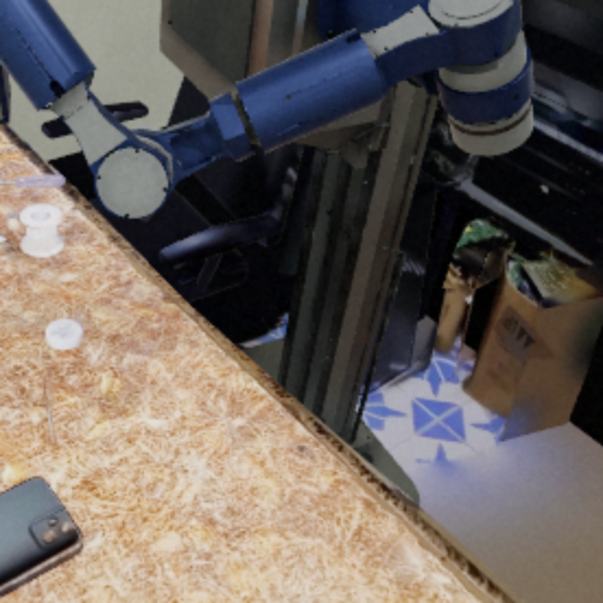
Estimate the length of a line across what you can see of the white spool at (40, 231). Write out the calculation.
Actual size ≈ 6.6 cm
Edges: (40, 203), (40, 257)
Size in pixels = 257 − 203 = 54 px
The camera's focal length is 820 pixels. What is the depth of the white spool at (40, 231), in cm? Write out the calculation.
Depth = focal length × actual size / size in pixels = 820 × 6.6 / 54 = 100.2 cm
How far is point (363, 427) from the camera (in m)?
1.658
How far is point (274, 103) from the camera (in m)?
0.678
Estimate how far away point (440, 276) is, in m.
2.433
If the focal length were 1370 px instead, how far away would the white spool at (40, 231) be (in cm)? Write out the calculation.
Depth = focal length × actual size / size in pixels = 1370 × 6.6 / 54 = 167.4 cm
